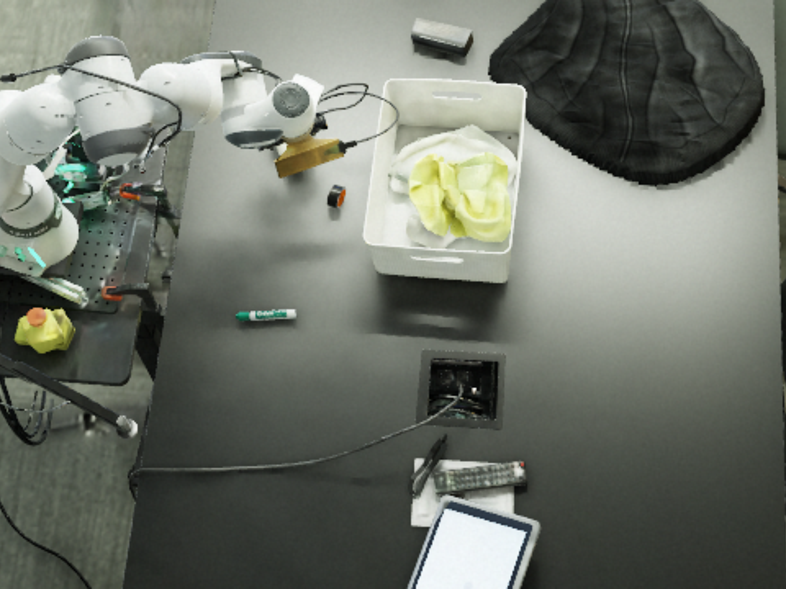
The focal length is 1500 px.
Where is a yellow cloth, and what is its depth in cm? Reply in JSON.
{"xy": [441, 198], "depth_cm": 299.9}
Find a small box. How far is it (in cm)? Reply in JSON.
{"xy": [446, 41], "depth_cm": 320.8}
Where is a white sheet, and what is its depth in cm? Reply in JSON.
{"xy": [423, 517], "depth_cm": 282.5}
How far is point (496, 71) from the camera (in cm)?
319.2
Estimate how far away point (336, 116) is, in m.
3.214
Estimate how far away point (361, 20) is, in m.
3.309
